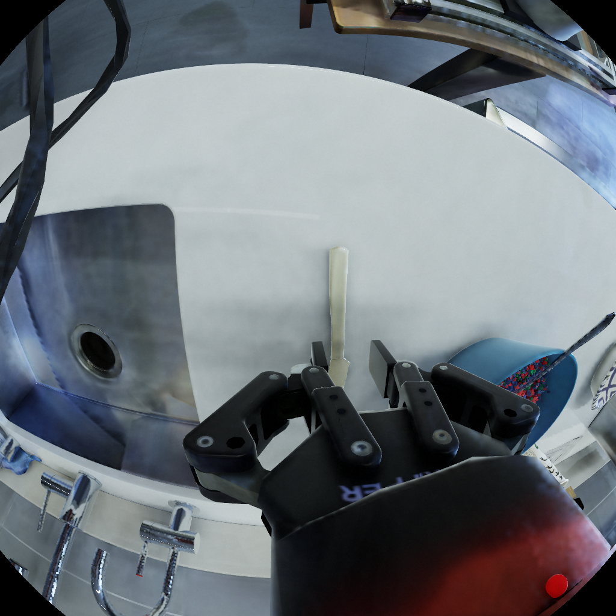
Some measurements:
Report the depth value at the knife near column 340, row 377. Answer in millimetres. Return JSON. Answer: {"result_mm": 203}
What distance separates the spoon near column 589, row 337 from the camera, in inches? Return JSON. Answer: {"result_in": 4.5}
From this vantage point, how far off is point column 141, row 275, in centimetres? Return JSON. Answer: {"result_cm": 32.3}
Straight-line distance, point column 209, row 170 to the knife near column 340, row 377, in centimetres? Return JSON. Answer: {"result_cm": 17.1}
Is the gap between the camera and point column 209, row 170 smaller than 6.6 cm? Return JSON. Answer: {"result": false}
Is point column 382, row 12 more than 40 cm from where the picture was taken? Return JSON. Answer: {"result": false}
